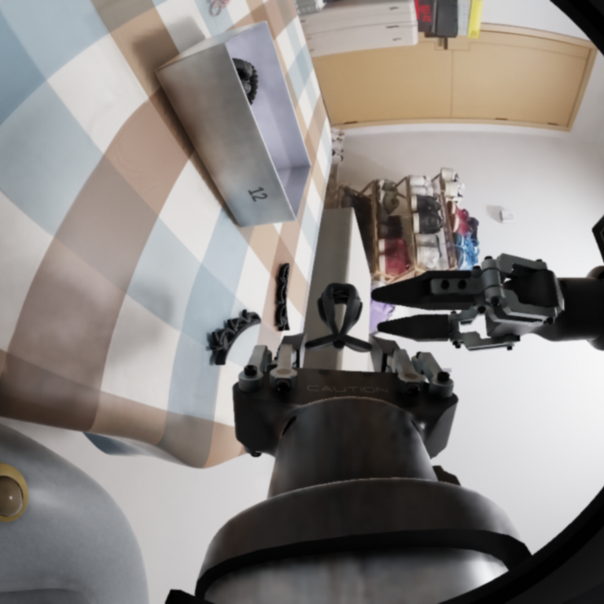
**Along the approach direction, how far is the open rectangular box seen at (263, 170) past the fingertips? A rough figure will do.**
About 4 centimetres.

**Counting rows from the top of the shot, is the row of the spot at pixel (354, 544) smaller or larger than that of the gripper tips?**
The row number is larger for the spot at pixel (354, 544).

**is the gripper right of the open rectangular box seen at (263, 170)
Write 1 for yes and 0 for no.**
1

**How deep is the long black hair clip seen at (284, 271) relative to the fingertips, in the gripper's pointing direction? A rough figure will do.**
20 centimetres.

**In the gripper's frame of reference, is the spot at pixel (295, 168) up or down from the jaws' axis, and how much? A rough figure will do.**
Go 16 centimetres up.

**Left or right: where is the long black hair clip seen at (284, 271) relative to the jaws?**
Pretty sure it's left.

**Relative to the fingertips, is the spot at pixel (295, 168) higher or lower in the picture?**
In the picture, the spot at pixel (295, 168) appears higher than the fingertips.

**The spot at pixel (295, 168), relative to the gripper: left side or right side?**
My answer: left.

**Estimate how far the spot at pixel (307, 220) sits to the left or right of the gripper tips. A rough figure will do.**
Just about 4 centimetres to the left.

